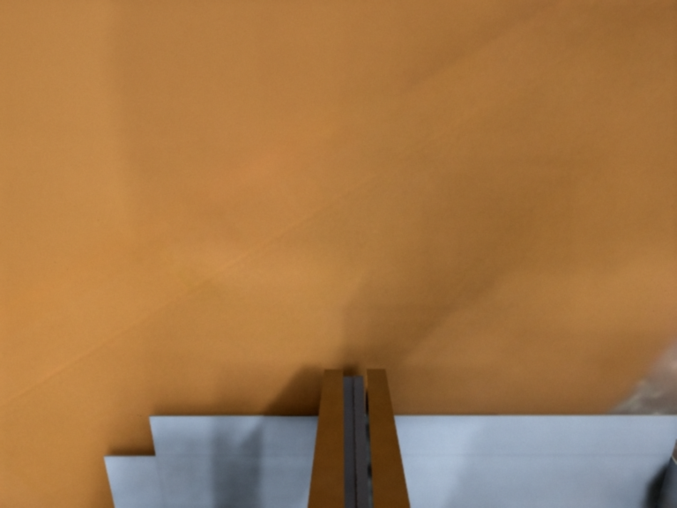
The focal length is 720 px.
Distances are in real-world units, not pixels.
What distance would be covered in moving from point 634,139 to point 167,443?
0.422ft

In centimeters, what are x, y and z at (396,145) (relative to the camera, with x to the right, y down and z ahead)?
(1.2, -2.2, 14.5)

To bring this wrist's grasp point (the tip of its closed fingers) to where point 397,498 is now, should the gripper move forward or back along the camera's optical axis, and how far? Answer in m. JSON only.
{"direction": "back", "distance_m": 0.033}

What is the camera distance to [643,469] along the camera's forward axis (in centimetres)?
18.5

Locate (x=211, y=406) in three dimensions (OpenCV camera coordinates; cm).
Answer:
(-3.1, 3.7, 17.8)

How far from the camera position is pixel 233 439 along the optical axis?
0.591ft

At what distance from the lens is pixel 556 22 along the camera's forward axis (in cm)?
13.3

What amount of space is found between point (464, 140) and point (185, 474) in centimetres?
11.0

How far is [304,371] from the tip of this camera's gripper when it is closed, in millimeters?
18

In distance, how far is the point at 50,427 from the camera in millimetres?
181

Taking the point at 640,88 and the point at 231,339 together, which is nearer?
the point at 640,88

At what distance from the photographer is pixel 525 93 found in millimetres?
140

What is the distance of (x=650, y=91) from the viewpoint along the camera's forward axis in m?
0.140

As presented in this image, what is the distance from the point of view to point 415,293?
162 mm

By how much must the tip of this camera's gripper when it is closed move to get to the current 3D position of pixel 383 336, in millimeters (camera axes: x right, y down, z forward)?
(7, -13, 8)

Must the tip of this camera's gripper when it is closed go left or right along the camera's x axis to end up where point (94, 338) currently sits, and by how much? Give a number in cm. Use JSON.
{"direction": "left", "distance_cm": 6.0}

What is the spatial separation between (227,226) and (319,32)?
45mm

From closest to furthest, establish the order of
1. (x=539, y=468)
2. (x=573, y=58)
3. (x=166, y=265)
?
(x=573, y=58), (x=166, y=265), (x=539, y=468)

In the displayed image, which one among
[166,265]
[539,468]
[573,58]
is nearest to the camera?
[573,58]

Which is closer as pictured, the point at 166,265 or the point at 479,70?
the point at 479,70

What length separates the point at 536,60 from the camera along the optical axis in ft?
0.449

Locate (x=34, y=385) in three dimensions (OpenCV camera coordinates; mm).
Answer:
(-73, 32, 175)

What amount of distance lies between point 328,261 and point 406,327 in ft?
0.082

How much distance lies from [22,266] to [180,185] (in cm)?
4.2

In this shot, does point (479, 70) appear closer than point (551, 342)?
Yes

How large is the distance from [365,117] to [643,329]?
0.269 feet

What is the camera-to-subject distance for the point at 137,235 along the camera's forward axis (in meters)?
0.155
